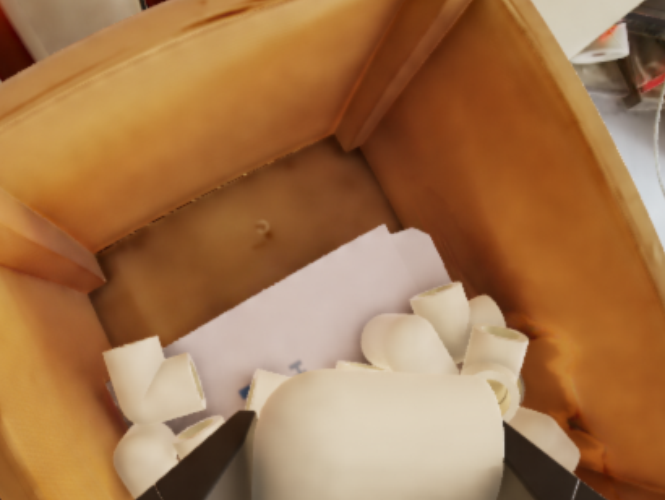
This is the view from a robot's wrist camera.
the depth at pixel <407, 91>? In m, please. Pixel <407, 91> sits about 0.343 m away.
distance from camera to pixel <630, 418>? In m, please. Somewhere near 0.270 m.
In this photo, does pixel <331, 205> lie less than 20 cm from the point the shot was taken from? No
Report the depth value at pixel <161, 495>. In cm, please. Looks like 7.5 cm.
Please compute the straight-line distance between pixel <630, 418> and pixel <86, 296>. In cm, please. Roughly 41.1 cm in a straight line.
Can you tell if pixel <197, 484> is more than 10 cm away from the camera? No
